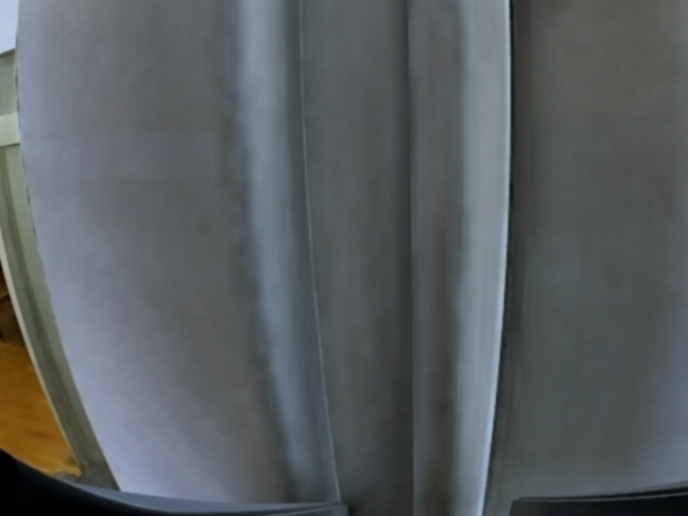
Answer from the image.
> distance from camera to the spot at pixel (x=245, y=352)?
about 6.0 centimetres
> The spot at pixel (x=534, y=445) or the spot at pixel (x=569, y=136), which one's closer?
the spot at pixel (x=569, y=136)
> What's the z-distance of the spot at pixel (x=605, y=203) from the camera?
about 7.2 centimetres
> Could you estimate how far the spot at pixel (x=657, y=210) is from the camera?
about 6.9 centimetres
